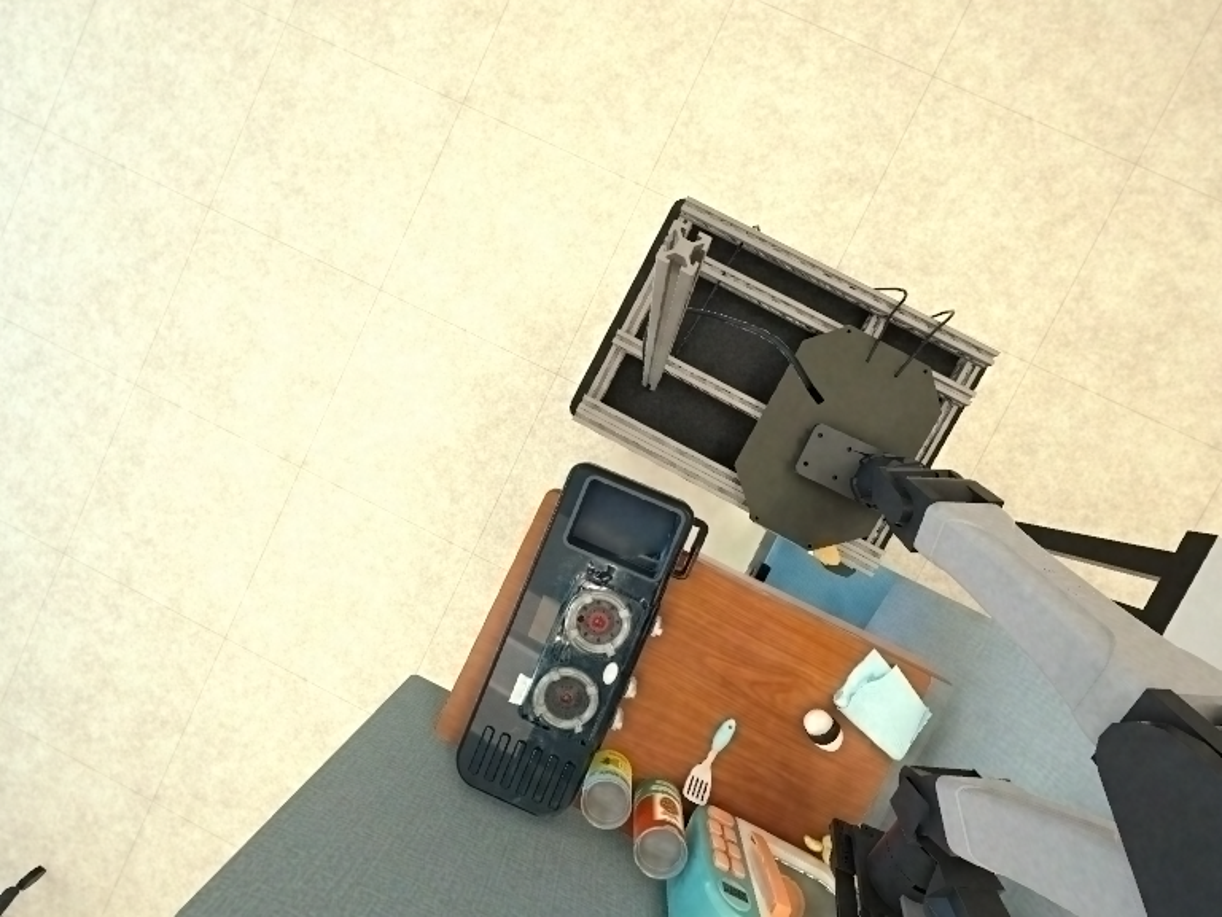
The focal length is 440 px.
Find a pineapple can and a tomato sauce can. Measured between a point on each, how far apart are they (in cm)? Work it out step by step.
Pineapple can: pixel (603, 792), depth: about 57.3 cm
Tomato sauce can: pixel (664, 822), depth: about 54.4 cm
Gap in the image plane: about 7.7 cm
Depth gap = 57.3 - 54.4 = 2.9 cm
Distance = sqrt(gap in the image plane^2 + depth gap^2) = sqrt(7.7^2 + 2.9^2) = 8.2 cm
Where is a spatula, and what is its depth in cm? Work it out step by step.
Pixel: (724, 734)
Edges: (692, 801), (721, 726)
Span in pixels = sqrt((721 - 692)^2 + (801 - 726)^2) = 80 px
Actual span: about 10.8 cm
Distance from the camera = focal length * actual span / span in pixels = 440 * 10.8 / 80 = 59.4 cm
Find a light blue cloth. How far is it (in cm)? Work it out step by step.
Pixel: (887, 706)
Edges: (851, 673), (917, 734)
Span in pixels = sqrt((917 - 851)^2 + (734 - 673)^2) = 90 px
Actual span: about 11.5 cm
Distance from the camera = focal length * actual span / span in pixels = 440 * 11.5 / 90 = 56.2 cm
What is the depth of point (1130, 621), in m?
0.277
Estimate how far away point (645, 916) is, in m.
0.536
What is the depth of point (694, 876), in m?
0.516
